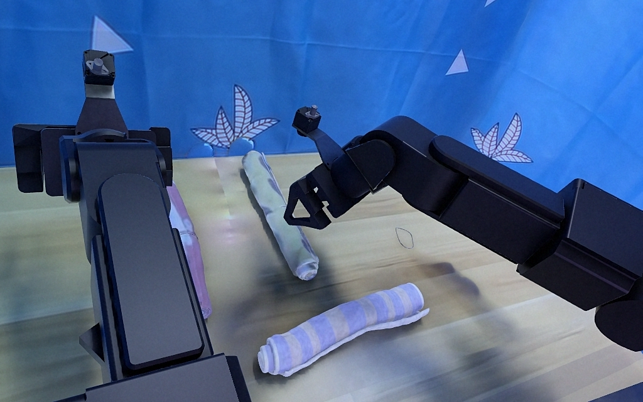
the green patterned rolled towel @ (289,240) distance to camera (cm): 64.0
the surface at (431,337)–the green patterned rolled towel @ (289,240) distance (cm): 25.8
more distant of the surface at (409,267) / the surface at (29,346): surface at (409,267)
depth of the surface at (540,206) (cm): 41.5
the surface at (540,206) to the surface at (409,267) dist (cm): 32.3
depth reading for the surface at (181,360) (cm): 24.2
